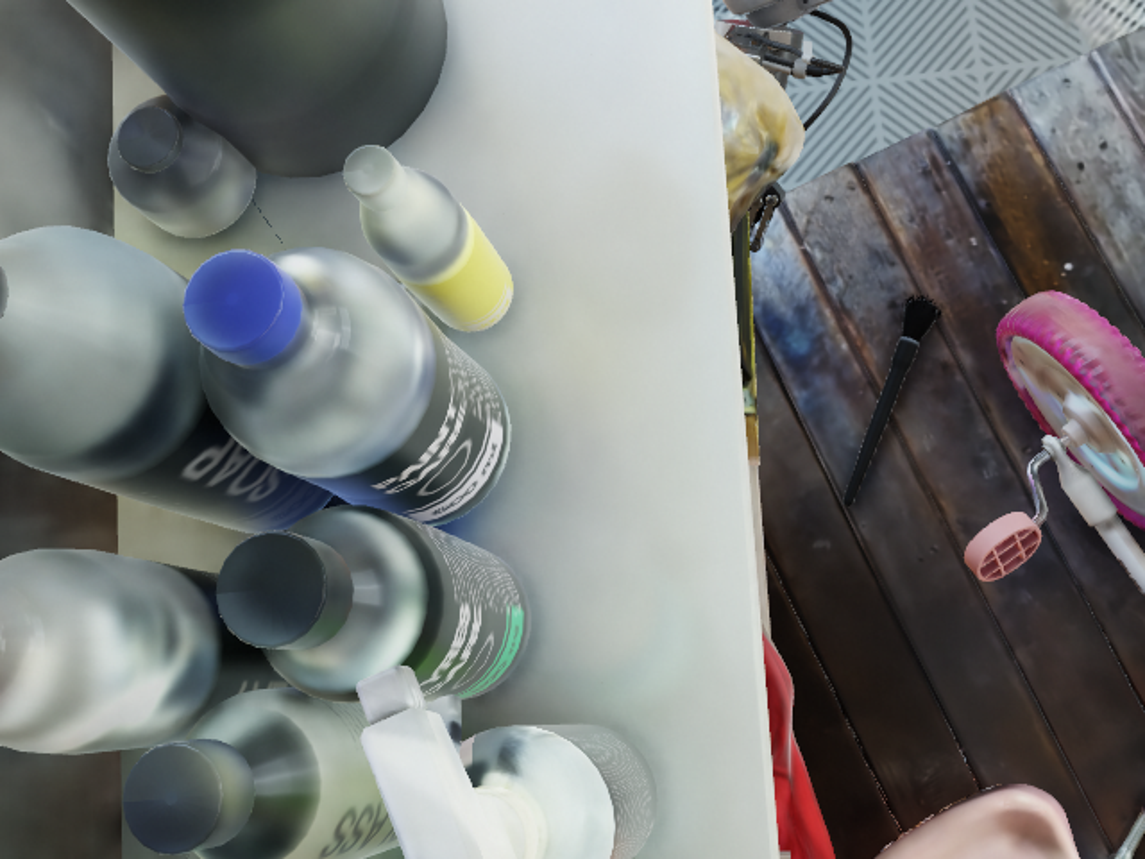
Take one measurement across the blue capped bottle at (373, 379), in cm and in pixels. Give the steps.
True size ≈ 7.5 cm
Opposite edges: (300, 477), (424, 313)
Apparent size = sqrt((424 - 300)^2 + (477 - 313)^2) = 206 px
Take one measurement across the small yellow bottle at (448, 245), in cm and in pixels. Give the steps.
True size ≈ 4.0 cm
Opposite edges: (402, 284), (475, 223)
Apparent size = sqrt((475 - 402)^2 + (284 - 223)^2) = 95 px
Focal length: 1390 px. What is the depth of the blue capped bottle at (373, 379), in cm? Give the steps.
Depth = focal length * true size / apparent size = 1390 * 7.5 / 206 = 50.6 cm
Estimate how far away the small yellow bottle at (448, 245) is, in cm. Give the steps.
Depth = focal length * true size / apparent size = 1390 * 4.0 / 95 = 58.5 cm
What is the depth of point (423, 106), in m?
0.69
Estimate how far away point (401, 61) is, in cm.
65.6
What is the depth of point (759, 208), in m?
1.20
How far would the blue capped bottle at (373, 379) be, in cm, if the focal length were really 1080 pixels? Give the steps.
Depth = focal length * true size / apparent size = 1080 * 7.5 / 206 = 39.3 cm
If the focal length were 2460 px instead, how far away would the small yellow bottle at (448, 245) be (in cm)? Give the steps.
Depth = focal length * true size / apparent size = 2460 * 4.0 / 95 = 103.6 cm
